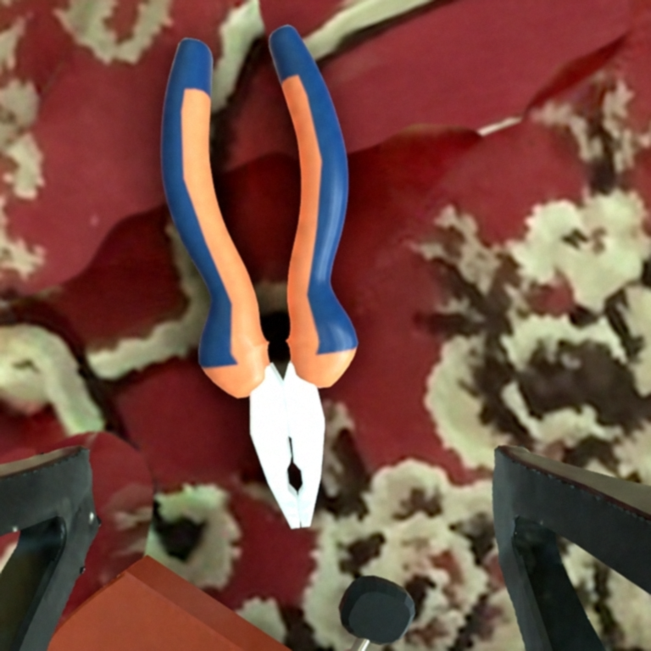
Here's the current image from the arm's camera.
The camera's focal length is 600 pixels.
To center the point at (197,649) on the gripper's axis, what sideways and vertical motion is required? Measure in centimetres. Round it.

left by 3, down by 6

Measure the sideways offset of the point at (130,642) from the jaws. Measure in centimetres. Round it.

left by 4

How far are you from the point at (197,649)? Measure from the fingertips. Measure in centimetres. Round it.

7

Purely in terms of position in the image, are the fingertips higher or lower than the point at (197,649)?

Higher

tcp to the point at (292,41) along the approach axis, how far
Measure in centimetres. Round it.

11

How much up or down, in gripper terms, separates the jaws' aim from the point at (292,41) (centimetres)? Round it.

up by 9

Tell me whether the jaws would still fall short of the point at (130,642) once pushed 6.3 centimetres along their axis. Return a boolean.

False

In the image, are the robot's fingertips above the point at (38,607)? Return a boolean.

True

